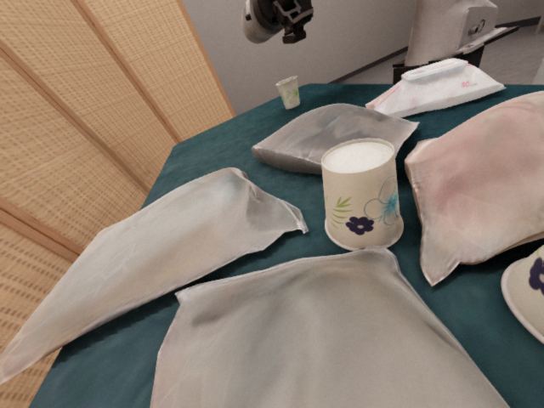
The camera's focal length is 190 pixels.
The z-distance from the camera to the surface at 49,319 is 20.7 cm.
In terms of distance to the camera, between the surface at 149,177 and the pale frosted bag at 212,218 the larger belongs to the surface at 149,177.
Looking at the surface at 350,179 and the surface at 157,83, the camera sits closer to the surface at 350,179.
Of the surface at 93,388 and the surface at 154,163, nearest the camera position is the surface at 93,388.
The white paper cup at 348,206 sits 14.9 cm from the camera.
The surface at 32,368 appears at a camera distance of 44.3 cm.
